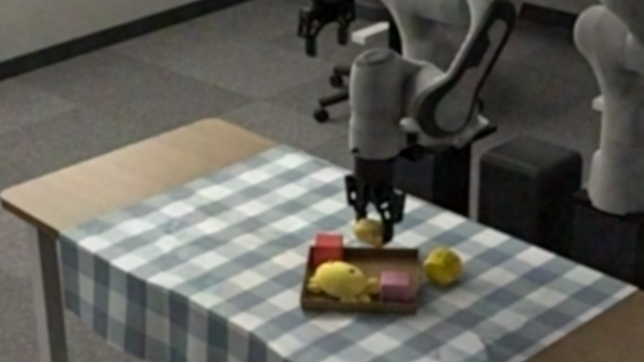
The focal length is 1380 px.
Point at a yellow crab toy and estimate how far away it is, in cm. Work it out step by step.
Location: (340, 283)
Edges: (316, 273), (376, 292)
Apparent size = √((376 − 316)² + (292 − 273)²) = 63 px
Physical size ≈ 11.0 cm
Distance from the camera = focal length × physical size ÷ apparent size = 1380 × 11.0 ÷ 63 = 241.0 cm
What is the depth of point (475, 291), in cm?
243.6
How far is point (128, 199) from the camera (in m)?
2.82
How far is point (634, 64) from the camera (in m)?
2.57
